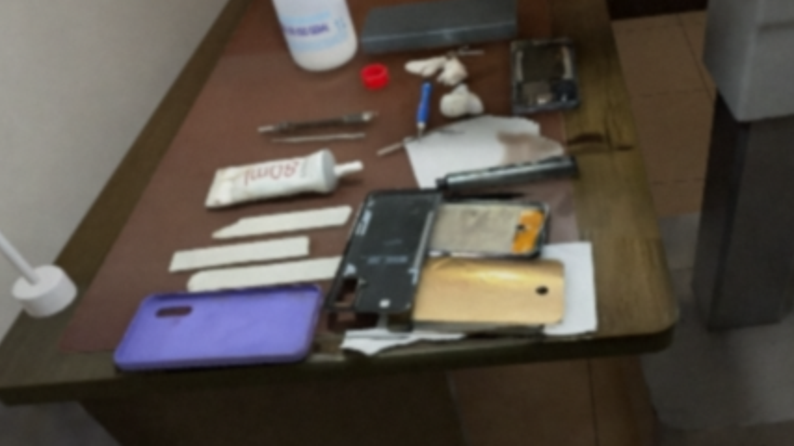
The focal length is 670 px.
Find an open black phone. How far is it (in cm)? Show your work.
Location: (538, 93)
Edge pixels: (511, 78), (576, 71)
Apparent size = sqrt((576 - 511)^2 + (78 - 71)^2) = 65 px
Real size ≈ 7.4 cm
Distance from the camera = focal length * real size / apparent size = 670 * 7.4 / 65 = 76.3 cm
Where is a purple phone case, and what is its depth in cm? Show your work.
Location: (244, 320)
Edge pixels: (126, 331), (315, 322)
Apparent size = sqrt((315 - 126)^2 + (331 - 322)^2) = 189 px
Real size ≈ 16.3 cm
Distance from the camera = focal length * real size / apparent size = 670 * 16.3 / 189 = 57.8 cm
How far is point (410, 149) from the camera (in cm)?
70.7
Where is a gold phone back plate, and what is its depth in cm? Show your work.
Location: (437, 298)
Edge pixels: (416, 288), (563, 291)
Apparent size = sqrt((563 - 416)^2 + (291 - 288)^2) = 147 px
Real size ≈ 11.8 cm
Distance from the camera = focal length * real size / apparent size = 670 * 11.8 / 147 = 53.8 cm
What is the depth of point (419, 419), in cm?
66.2
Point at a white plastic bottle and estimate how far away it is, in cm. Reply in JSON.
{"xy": [304, 8], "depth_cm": 79.1}
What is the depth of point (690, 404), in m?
1.046
